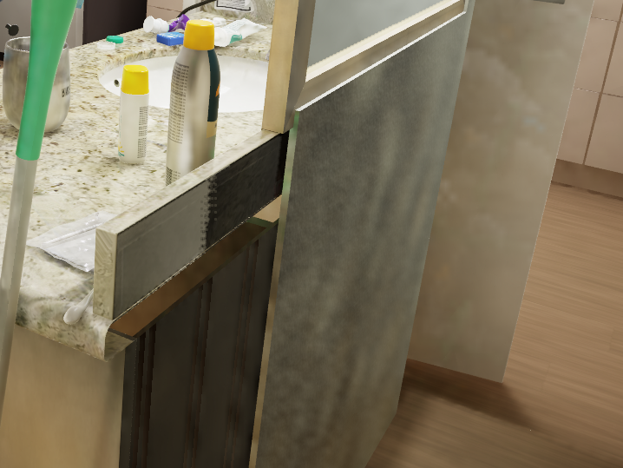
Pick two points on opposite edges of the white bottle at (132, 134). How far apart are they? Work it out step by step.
True size ≈ 8.6 cm
Endpoints: (131, 163), (134, 94)
Size in pixels = √((134 − 131)² + (163 − 94)²) = 69 px
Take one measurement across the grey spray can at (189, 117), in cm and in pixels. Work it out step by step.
True size ≈ 5.2 cm
Endpoints: (169, 116), (217, 119)
Size in pixels = √((217 − 169)² + (119 − 116)²) = 48 px
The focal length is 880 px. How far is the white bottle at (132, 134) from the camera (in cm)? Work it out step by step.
Distance from the camera = focal length × true size ÷ size in pixels = 880 × 8.6 ÷ 69 = 109.7 cm
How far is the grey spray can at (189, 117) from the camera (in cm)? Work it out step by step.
Distance from the camera = focal length × true size ÷ size in pixels = 880 × 5.2 ÷ 48 = 95.3 cm
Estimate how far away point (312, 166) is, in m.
1.055
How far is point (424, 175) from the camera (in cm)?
164.5
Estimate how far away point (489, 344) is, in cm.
210.9
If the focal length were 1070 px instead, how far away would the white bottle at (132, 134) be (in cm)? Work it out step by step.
Distance from the camera = focal length × true size ÷ size in pixels = 1070 × 8.6 ÷ 69 = 133.4 cm
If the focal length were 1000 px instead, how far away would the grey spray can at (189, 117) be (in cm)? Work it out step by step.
Distance from the camera = focal length × true size ÷ size in pixels = 1000 × 5.2 ÷ 48 = 108.3 cm
